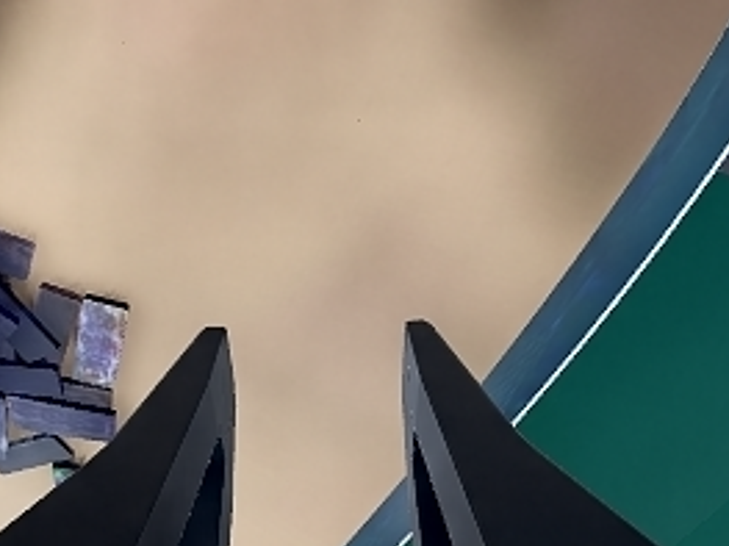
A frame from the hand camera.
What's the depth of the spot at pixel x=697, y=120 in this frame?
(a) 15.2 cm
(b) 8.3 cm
a
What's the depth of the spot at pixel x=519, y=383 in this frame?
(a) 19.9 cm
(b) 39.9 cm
a
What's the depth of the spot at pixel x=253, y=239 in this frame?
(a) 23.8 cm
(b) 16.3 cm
b
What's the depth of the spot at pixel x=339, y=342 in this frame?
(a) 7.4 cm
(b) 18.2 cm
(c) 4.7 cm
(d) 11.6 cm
b
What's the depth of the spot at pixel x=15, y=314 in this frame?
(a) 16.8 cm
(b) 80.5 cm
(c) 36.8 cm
a
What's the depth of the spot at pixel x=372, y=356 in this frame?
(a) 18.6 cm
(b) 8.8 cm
a
